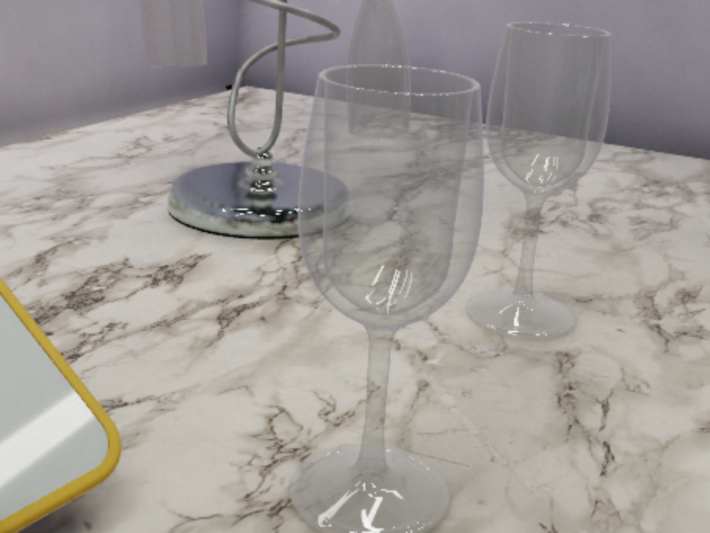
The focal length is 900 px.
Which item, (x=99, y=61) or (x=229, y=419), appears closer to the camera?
(x=229, y=419)

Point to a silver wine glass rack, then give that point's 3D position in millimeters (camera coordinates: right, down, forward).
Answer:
[226,188], at (-102, -62, 723)

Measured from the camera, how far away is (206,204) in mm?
686

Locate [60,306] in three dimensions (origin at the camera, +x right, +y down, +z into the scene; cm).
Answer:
(-17.9, 2.4, 55.3)

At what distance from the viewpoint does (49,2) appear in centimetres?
95.3

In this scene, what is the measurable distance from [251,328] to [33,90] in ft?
1.807

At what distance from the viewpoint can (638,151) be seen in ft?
3.342

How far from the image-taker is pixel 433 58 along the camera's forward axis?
116.1cm

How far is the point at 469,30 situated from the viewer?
1.129m

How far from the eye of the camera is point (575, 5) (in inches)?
41.83

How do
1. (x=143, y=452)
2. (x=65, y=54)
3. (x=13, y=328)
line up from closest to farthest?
(x=13, y=328)
(x=143, y=452)
(x=65, y=54)

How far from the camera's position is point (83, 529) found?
362mm

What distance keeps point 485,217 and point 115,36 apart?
534 mm

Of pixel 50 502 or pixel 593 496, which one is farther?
pixel 593 496

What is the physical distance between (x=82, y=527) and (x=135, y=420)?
3.18 inches

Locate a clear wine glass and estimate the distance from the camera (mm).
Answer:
[170,27], 786 mm

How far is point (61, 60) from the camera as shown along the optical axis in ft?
3.237

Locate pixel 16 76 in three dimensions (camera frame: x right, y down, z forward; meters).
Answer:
(-0.347, -0.195, 0.935)

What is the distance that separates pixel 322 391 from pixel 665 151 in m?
0.739
